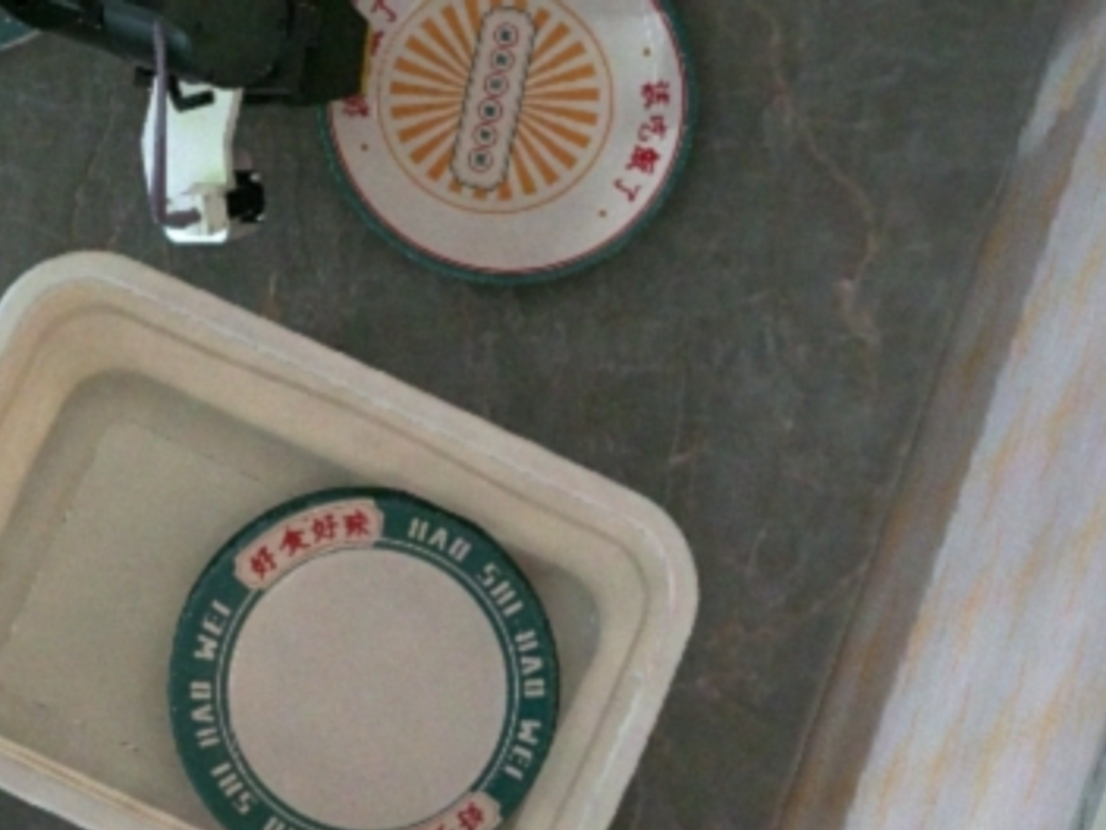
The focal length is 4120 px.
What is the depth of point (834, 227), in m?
1.99
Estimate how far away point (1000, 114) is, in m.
2.00
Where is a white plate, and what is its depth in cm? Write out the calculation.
Pixel: (353, 749)
Edges: (188, 778), (533, 605)
Size in the image = sqrt((533 - 188)^2 + (778 - 605)^2) = 386 px
Real size ≈ 18.0 cm
Depth = focal length * real size / size in the image = 4120 * 18.0 / 386 = 192.1 cm
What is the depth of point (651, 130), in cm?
197.9
